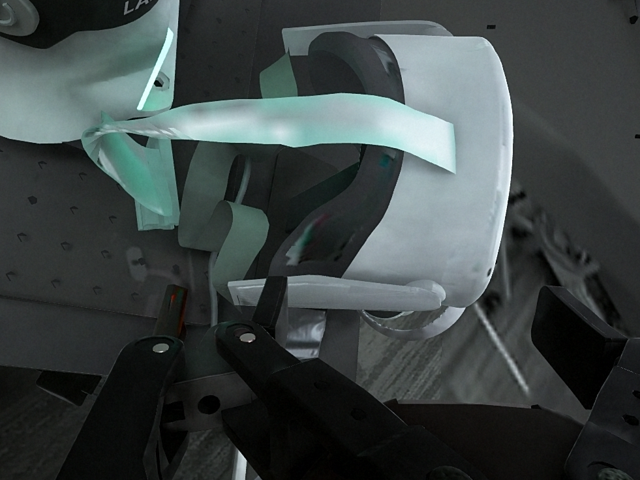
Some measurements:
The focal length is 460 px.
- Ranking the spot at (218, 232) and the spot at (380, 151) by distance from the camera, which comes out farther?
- The spot at (218, 232)
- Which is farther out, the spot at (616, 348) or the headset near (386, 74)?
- The headset near (386, 74)
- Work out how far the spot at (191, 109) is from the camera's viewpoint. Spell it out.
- Twenty-two centimetres
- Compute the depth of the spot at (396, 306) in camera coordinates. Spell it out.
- Twenty-five centimetres
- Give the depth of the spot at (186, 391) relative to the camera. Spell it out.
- Eleven centimetres
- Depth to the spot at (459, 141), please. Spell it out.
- Twenty-four centimetres
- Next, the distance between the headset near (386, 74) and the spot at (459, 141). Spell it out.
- Six centimetres
